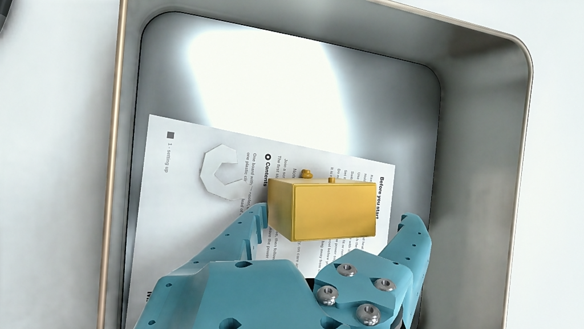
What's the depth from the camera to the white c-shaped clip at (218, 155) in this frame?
Along the camera's viewing axis, the white c-shaped clip at (218, 155) is 0.165 meters out.
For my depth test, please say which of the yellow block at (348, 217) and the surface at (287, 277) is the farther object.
Depth comparison of the yellow block at (348, 217) and the surface at (287, 277): the farther is the yellow block at (348, 217).
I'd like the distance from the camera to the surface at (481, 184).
The depth at the surface at (481, 184) is 0.178 meters.
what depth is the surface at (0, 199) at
The surface at (0, 199) is at a depth of 0.145 meters.
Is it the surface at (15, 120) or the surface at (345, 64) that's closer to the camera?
The nearer to the camera, of the surface at (15, 120) and the surface at (345, 64), is the surface at (15, 120).
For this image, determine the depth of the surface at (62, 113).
The range from the camera to the surface at (62, 113) is 0.151 meters.
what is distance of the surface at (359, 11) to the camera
Relative to the camera, the surface at (359, 11) sits at a depth of 0.144 meters.
